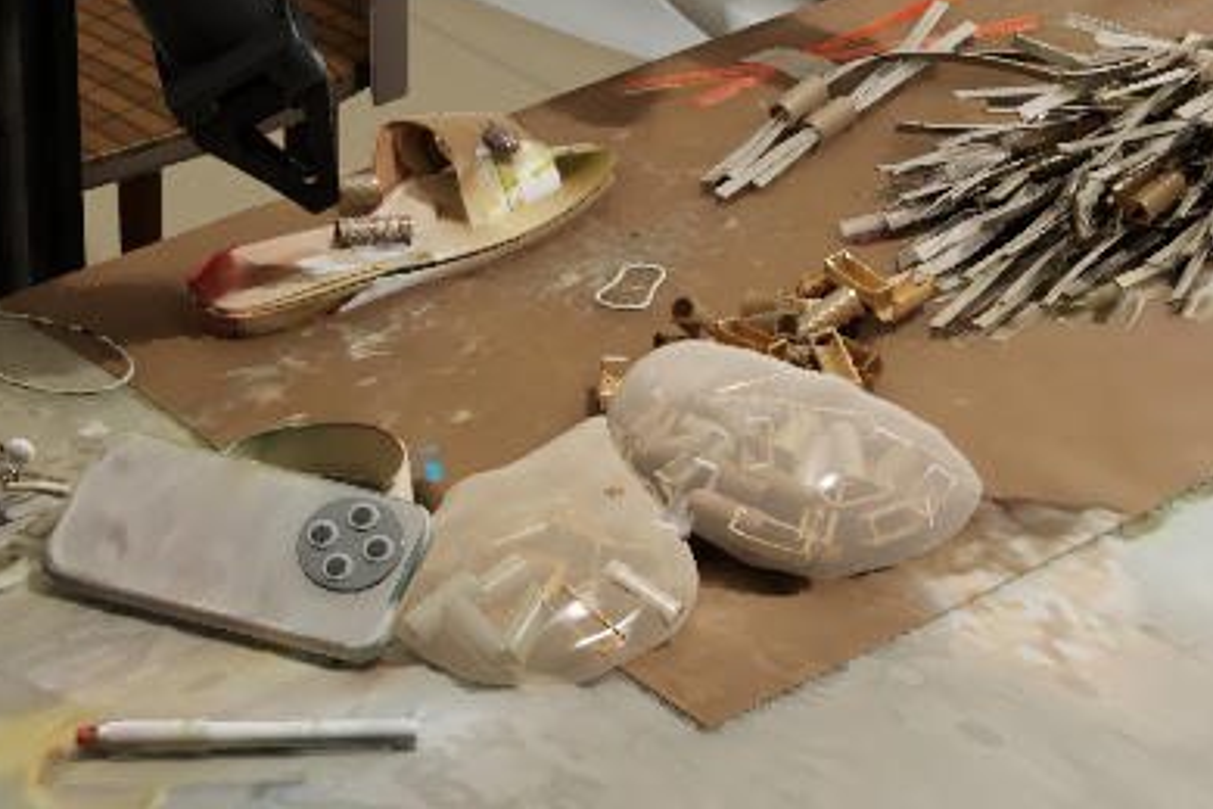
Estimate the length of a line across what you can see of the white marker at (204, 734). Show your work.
True size ≈ 13.4 cm
Opposite edges: (75, 738), (416, 729)
Apparent size = √((416 − 75)² + (738 − 729)²) = 341 px
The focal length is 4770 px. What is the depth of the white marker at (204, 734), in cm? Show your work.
Depth = focal length × true size / apparent size = 4770 × 13.4 / 341 = 187.4 cm
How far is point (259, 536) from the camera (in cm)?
197.1
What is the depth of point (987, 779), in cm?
185.6
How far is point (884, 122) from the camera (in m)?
2.375
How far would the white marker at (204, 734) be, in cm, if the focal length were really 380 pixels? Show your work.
Depth = focal length × true size / apparent size = 380 × 13.4 / 341 = 14.9 cm
